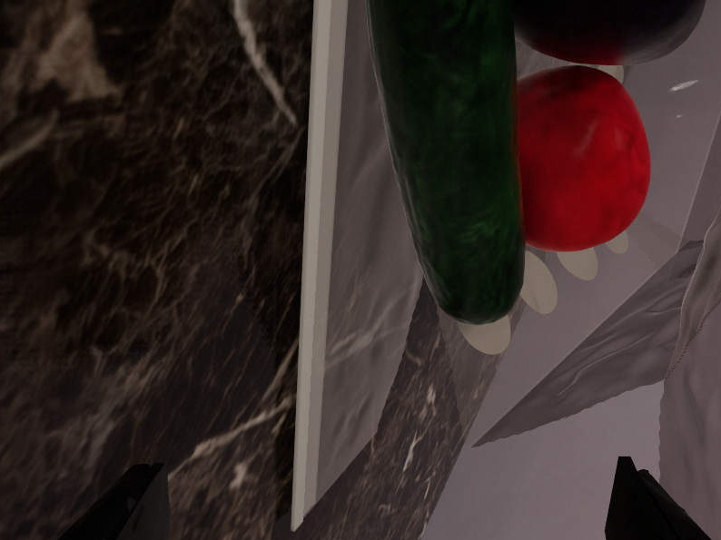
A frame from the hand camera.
I'm trying to aim at the green cucumber — tell me the sideways and up/down shift. (in metres)
0.015 m right; 0.027 m up
What lateral and vertical jog brings the TCP onto the line toward the surface at [160, 278]? (in metres)
0.046 m left; 0.003 m up
Does the TCP fall short of the green cucumber after 0.2 m along its heading? True or false?
False
